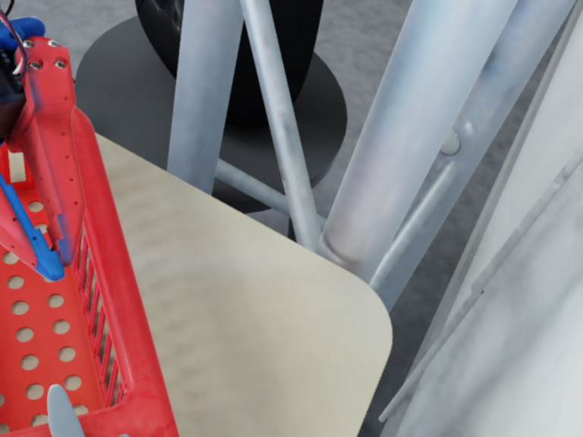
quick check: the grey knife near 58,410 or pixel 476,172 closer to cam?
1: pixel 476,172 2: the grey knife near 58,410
2
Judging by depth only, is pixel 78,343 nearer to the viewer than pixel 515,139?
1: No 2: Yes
2
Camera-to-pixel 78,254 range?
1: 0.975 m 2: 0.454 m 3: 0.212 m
2
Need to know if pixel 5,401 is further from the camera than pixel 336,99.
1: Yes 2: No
2
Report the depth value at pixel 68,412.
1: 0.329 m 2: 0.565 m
1
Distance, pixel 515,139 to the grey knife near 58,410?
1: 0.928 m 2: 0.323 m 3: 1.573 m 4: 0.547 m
3
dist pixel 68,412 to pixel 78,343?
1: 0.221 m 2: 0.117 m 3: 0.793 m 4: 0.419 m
2
